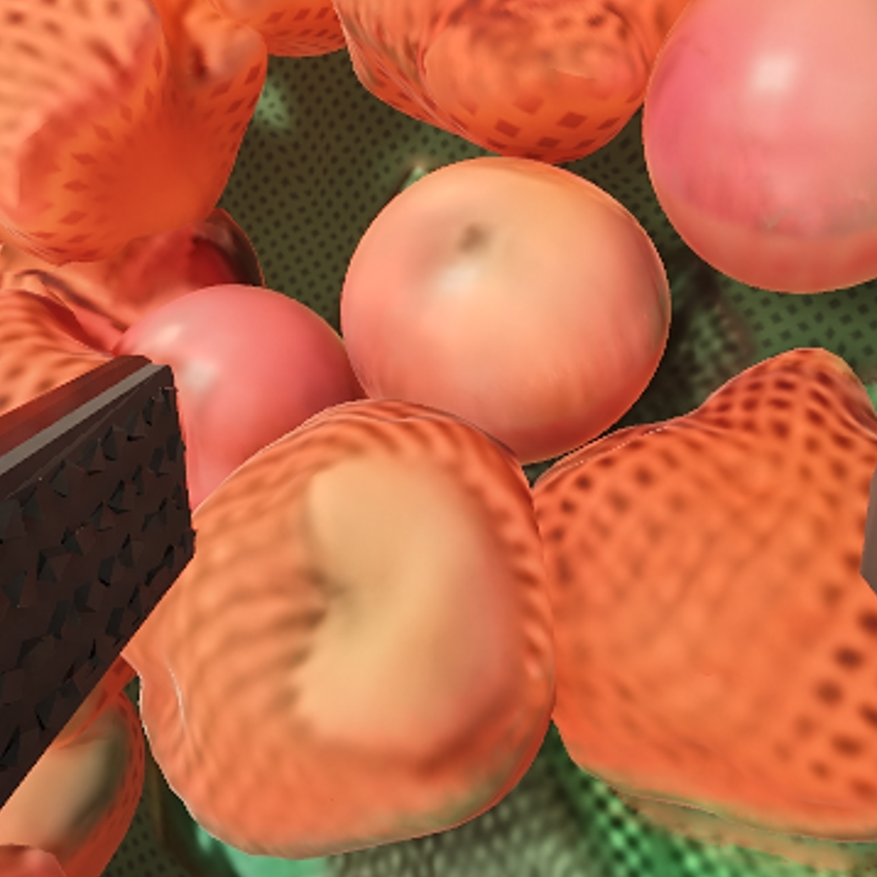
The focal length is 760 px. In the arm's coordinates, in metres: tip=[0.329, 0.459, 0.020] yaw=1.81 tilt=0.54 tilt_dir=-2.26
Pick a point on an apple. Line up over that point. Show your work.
Apple: pixel (579, 287)
Where the gripper would land: (643, 473)
Offset right in the picture ≈ -0.017 m
Offset up in the picture ≈ 0.041 m
Picture right, in the arm's axes = (cos(yaw), sin(yaw)) = (cos(1.81), sin(1.81)) = (-0.237, 0.972)
Picture up, in the arm's axes = (-sin(yaw), cos(yaw)) = (-0.972, -0.237)
Move = offset right * picture right + offset up * picture up = -0.017 * (-0.237, 0.972) + 0.041 * (-0.972, -0.237) = (-0.036, -0.026) m
Goal = tip + move = (0.329, 0.459) + (-0.036, -0.026) = (0.293, 0.433) m
Length of the move = sqrt((-0.036)^2 + (-0.026)^2) = 0.044 m
Lined up before moving (within 0.02 m)? 0.044 >= 0.02, so no
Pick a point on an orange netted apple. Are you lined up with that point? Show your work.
Orange netted apple: pixel (263, 684)
Where the gripper would land: (643, 473)
Offset right in the picture ≈ -0.061 m
Offset up in the picture ≈ -0.040 m
Picture right, in the arm's axes = (cos(yaw), sin(yaw)) = (cos(1.81), sin(1.81)) = (-0.237, 0.972)
Picture up, in the arm's axes = (-sin(yaw), cos(yaw)) = (-0.972, -0.237)
Move = offset right * picture right + offset up * picture up = -0.061 * (-0.237, 0.972) + (-0.040) * (-0.972, -0.237) = (0.053, -0.050) m
Goal = tip + move = (0.329, 0.459) + (0.053, -0.050) = (0.382, 0.409) m
Length of the move = sqrt(0.053^2 + (-0.050)^2) = 0.073 m
Lined up (within 0.02 m)? 0.073 >= 0.02, so no
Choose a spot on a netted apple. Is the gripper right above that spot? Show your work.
Netted apple: pixel (47, 104)
Where the gripper would land: (643, 473)
Offset right in the picture ≈ -0.125 m
Offset up in the picture ≈ 0.077 m
Picture right, in the arm's axes = (cos(yaw), sin(yaw)) = (cos(1.81), sin(1.81)) = (-0.237, 0.972)
Picture up, in the arm's axes = (-sin(yaw), cos(yaw)) = (-0.972, -0.237)
Move = offset right * picture right + offset up * picture up = -0.125 * (-0.237, 0.972) + 0.077 * (-0.972, -0.237) = (-0.045, -0.140) m
Goal = tip + move = (0.329, 0.459) + (-0.045, -0.140) = (0.284, 0.319) m
Length of the move = sqrt((-0.045)^2 + (-0.140)^2) = 0.147 m
Lined up (within 0.02 m)? 0.147 >= 0.02, so no
